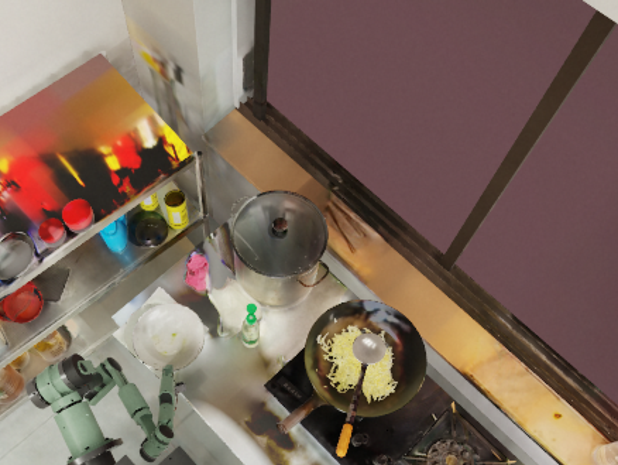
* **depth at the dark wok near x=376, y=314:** 2.24 meters
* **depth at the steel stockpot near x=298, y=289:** 2.36 meters
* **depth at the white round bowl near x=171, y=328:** 2.42 meters
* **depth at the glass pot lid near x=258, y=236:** 2.24 meters
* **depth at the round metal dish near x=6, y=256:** 2.31 meters
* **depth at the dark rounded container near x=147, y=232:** 2.83 meters
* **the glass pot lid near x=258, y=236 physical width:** 0.32 meters
